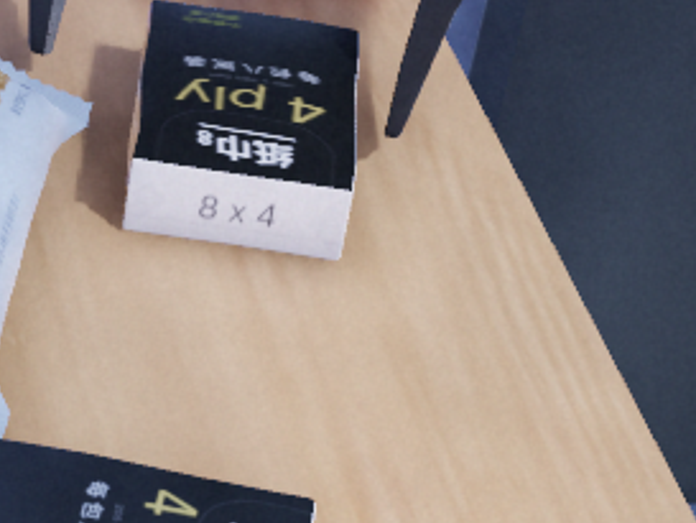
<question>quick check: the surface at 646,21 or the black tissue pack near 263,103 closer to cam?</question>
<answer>black tissue pack near 263,103</answer>
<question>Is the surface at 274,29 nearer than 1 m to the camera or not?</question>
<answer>Yes.</answer>
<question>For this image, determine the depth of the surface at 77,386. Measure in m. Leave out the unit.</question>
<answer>0.559</answer>
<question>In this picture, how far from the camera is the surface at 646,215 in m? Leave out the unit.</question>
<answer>1.178</answer>
